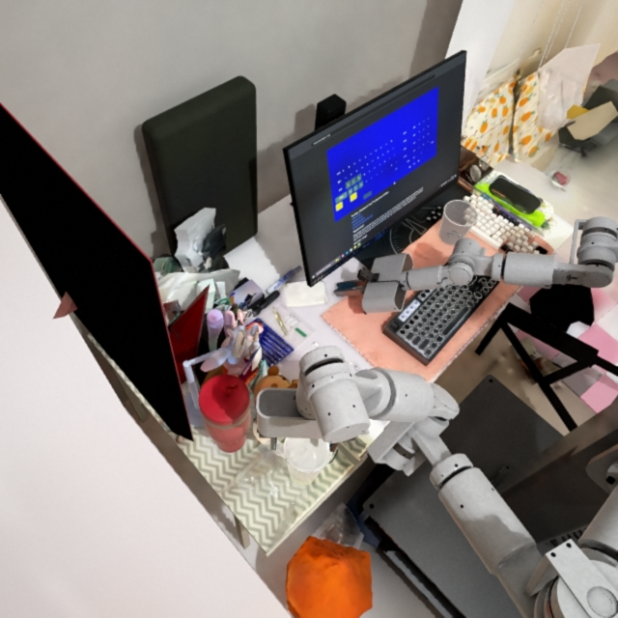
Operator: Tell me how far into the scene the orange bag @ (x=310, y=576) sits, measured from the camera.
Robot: 1.27 meters
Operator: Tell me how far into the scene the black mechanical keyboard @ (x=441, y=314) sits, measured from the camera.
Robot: 1.32 meters
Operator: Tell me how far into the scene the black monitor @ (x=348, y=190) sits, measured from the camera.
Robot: 1.15 meters
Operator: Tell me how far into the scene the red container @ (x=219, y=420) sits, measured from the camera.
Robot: 0.95 meters
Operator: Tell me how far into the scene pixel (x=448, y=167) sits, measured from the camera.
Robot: 1.39 meters
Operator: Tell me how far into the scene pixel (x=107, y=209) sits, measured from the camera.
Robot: 1.14 meters
